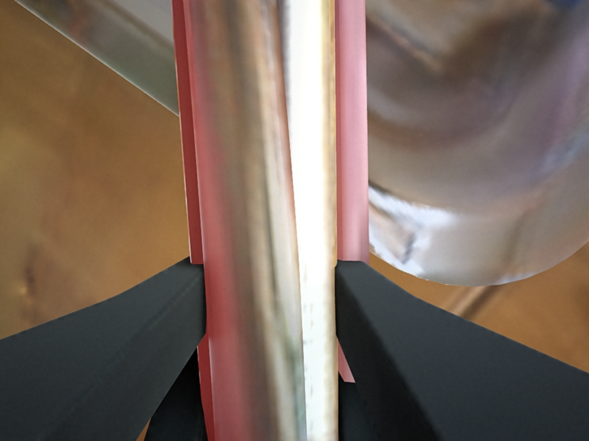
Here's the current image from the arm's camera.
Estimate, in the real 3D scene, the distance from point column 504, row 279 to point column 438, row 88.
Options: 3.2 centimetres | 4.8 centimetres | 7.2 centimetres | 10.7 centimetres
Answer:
7.2 centimetres
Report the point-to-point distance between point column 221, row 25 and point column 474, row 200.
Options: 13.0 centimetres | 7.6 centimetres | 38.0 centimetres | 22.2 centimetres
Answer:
7.6 centimetres
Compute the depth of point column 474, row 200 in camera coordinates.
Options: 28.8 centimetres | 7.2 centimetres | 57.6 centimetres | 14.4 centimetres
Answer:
14.4 centimetres
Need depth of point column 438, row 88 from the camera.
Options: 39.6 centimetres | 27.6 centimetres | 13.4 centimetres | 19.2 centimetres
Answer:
19.2 centimetres
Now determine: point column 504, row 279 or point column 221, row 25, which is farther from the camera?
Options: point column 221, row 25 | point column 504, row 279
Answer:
point column 504, row 279
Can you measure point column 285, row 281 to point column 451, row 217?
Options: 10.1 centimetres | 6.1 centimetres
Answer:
6.1 centimetres
